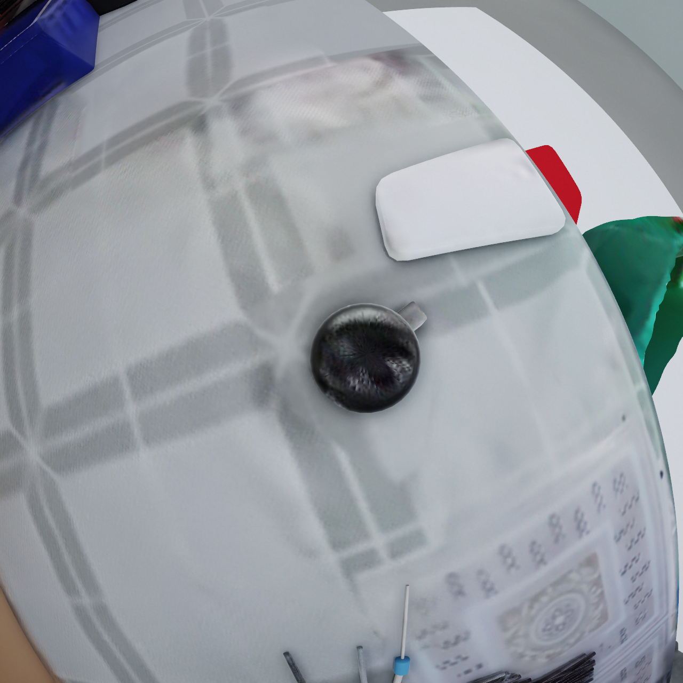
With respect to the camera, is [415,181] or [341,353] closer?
[341,353]

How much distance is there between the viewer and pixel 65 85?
0.965 ft

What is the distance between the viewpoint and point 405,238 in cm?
20.3

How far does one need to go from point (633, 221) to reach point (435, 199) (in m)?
0.324

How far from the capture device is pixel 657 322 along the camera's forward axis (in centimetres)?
39.6

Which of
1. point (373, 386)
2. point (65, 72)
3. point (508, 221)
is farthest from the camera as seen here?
point (65, 72)

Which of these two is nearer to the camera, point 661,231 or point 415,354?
point 415,354

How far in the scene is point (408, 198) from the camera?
20.9cm

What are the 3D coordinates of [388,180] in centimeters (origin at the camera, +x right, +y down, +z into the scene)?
(3.2, -10.9, 21.2)

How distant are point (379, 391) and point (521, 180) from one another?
0.192m

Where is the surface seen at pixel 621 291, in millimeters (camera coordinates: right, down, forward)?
(375, -67, 345)

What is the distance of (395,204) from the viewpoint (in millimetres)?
208

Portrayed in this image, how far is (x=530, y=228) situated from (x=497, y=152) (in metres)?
0.070

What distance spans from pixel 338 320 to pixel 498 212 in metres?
0.136

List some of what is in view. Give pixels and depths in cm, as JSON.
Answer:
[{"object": "black round disk", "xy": [346, 348], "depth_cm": 18.2}, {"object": "white rounded block", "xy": [482, 175], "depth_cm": 21.3}]

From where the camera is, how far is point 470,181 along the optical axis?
21.2 cm

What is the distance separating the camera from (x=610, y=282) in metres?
0.353

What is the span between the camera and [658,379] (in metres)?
0.386
